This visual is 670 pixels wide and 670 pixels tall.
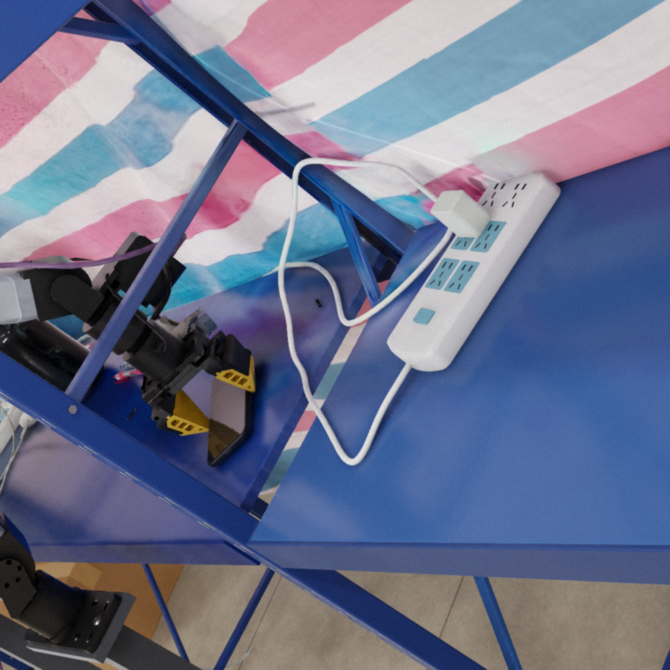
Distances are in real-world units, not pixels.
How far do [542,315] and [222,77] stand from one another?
16.53 inches

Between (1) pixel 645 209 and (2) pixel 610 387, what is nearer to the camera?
(2) pixel 610 387

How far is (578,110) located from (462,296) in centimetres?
19.7

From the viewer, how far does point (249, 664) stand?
253.0 centimetres

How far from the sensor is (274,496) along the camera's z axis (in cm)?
125.8

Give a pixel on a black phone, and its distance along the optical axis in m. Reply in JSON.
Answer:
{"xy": [237, 424], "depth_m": 1.399}

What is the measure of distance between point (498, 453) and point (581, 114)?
315 millimetres

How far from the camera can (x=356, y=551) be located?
110.0 centimetres

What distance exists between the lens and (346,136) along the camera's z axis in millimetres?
1243

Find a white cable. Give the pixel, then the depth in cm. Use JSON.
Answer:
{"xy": [287, 241], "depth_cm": 134.8}

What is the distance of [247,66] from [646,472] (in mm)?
587

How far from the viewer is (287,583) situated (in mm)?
2603

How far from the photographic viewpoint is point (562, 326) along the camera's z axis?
1.036m

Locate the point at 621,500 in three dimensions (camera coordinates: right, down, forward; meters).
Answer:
(0.200, 0.115, 0.854)

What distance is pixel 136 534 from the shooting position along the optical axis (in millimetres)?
1474

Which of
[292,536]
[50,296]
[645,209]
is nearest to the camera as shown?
[645,209]

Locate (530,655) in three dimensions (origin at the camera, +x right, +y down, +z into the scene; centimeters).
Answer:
(30.5, 49.9, 190.9)

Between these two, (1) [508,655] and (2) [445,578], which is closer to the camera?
(1) [508,655]

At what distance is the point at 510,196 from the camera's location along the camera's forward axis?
3.888 feet
